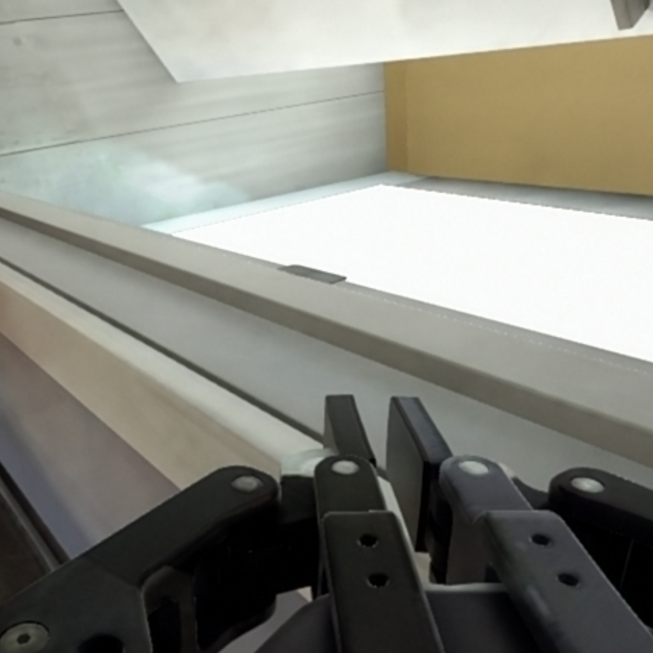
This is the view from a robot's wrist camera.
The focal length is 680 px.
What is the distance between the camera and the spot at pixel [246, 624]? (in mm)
I'd say 117 millimeters.
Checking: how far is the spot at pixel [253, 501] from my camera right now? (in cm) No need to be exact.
The depth is 11 centimeters.
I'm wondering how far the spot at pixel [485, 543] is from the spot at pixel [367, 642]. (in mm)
Roughly 33 millimeters.
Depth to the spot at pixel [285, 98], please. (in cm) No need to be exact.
153 centimeters.
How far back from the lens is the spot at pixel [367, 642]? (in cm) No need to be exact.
It's roughly 8 centimeters from the lens.
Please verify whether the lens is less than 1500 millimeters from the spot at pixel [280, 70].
yes
